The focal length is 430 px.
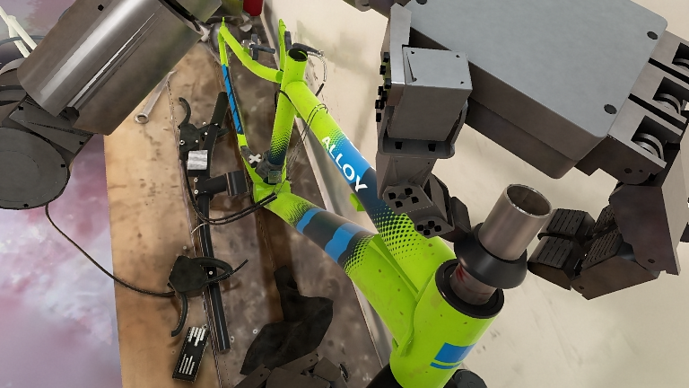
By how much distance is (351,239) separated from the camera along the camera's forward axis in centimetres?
44.5

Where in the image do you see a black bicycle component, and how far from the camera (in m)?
(185, 270), 0.765 m

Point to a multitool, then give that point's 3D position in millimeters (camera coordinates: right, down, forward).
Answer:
(187,365), at (-259, 282, 716)

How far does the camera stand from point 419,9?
0.196m

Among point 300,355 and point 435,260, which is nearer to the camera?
point 435,260

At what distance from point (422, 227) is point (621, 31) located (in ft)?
0.441

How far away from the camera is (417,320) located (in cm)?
31.7

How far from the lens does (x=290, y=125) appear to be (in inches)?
30.73

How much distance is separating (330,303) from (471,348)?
0.513m

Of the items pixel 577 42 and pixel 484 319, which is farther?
pixel 484 319

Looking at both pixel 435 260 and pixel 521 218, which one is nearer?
pixel 521 218

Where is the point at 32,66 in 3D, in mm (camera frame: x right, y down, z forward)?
(-209, -86, 291)

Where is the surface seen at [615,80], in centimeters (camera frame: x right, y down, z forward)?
(11.7, -4.9, 18.7)

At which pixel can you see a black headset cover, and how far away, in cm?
(505, 273), 25.8 cm

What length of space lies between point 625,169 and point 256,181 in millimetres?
768

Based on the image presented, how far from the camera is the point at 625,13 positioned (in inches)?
8.28

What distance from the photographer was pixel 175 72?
1075 mm

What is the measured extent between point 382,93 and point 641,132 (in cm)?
11.5

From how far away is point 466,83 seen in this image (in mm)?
167

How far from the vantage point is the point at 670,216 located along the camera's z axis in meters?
0.186

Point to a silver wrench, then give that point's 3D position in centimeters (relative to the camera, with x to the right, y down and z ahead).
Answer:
(150, 107), at (-44.5, -19.8, 99.4)
